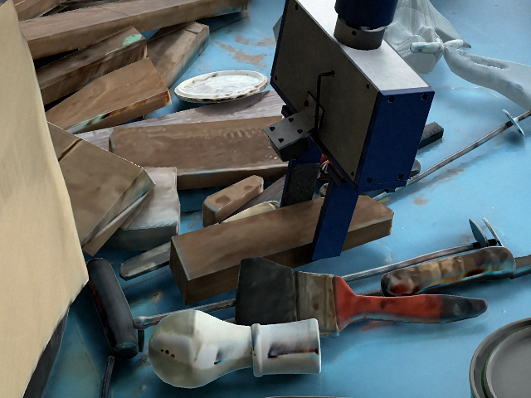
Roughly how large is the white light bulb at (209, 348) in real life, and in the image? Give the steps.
Actual size ~ 7.5 cm
Edge pixels: (148, 348), (252, 348)
Size in pixels = 252 - 148 = 104 px
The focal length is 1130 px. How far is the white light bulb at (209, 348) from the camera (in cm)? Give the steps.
Distance from the camera = focal length * actual size / size in pixels = 1130 * 7.5 / 104 = 81.5 cm
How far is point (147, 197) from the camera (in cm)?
96.9
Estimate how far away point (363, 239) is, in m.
0.926
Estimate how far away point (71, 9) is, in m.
1.192
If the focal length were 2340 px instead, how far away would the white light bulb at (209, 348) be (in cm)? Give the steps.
Distance from the camera = focal length * actual size / size in pixels = 2340 * 7.5 / 104 = 168.8 cm
